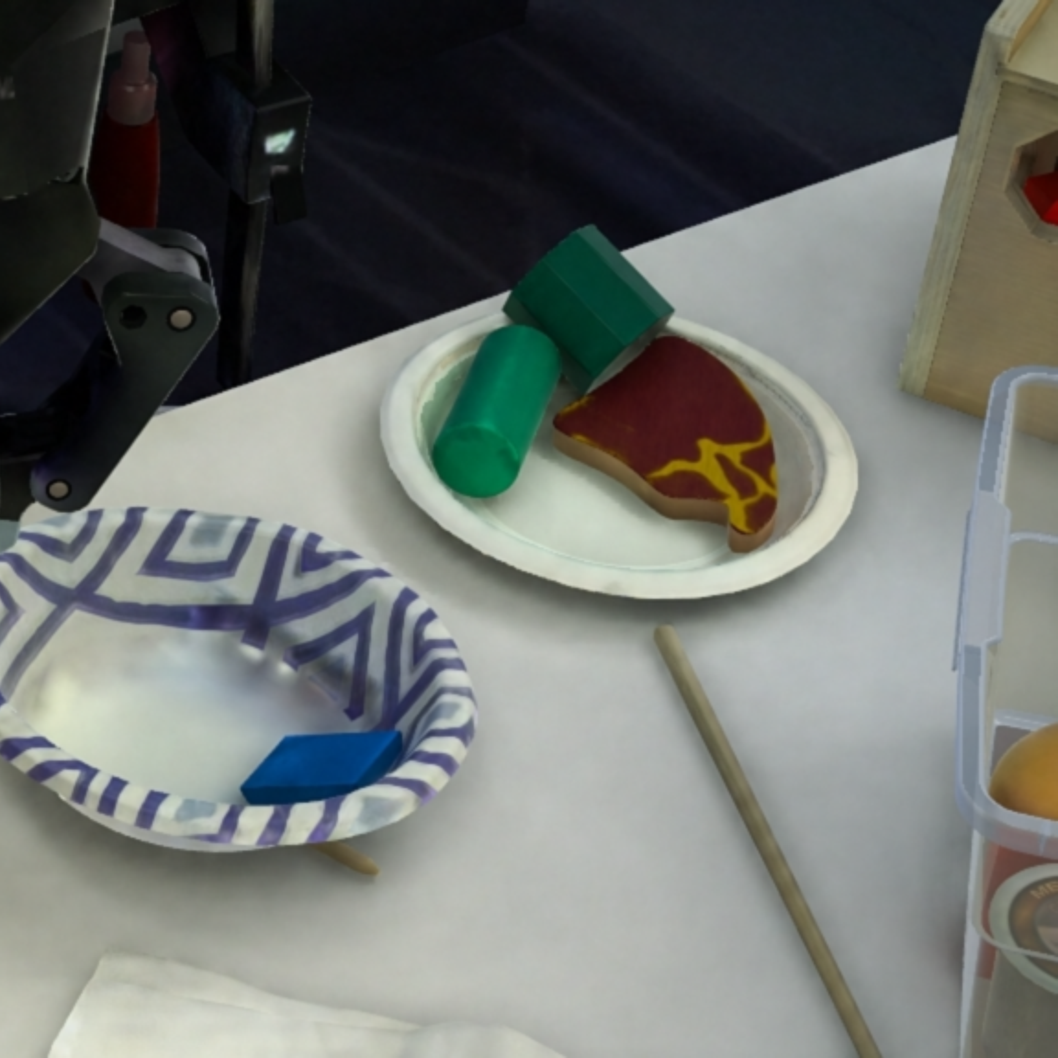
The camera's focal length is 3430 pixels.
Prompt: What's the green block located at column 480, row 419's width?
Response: around 27 millimetres

